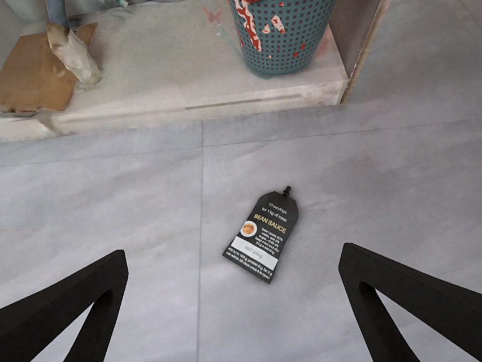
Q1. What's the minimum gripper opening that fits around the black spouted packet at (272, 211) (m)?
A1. About 0.095 m, judging by the image.

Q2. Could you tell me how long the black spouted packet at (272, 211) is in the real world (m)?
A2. close to 0.185 m

